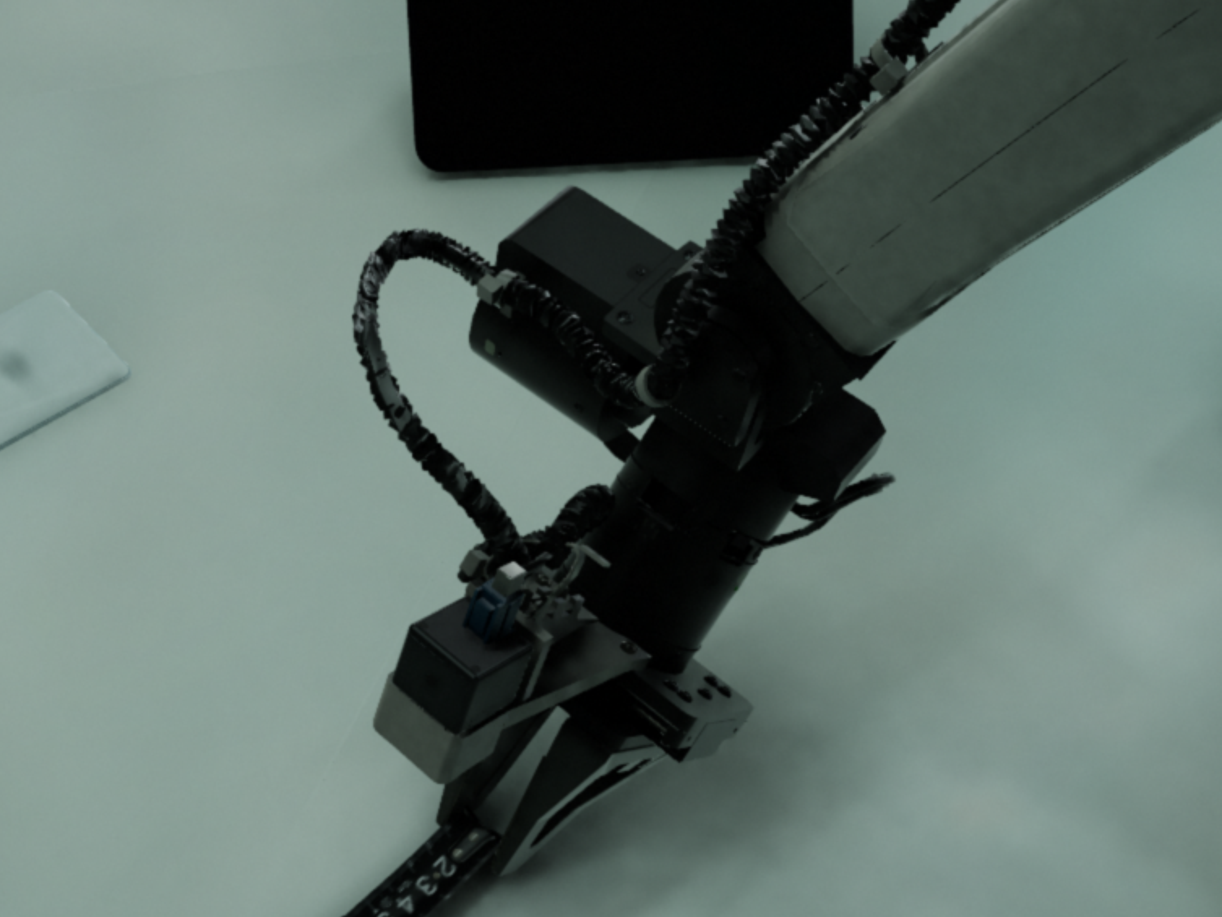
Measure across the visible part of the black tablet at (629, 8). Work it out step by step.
True span ≈ 22.5 cm
Endpoints: (407, 16), (853, 1)
Span in the image = √((853 - 407)² + (16 - 1)²) = 446 px
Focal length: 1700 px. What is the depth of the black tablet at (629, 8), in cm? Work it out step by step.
Distance = focal length · true span / span in the image = 1700 · 22.5 / 446 = 85.8 cm
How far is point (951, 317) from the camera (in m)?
0.812
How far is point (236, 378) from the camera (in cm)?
77.4
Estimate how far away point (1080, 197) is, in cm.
41.2
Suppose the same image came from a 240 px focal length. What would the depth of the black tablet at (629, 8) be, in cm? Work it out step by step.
Distance = focal length · true span / span in the image = 240 · 22.5 / 446 = 12.1 cm
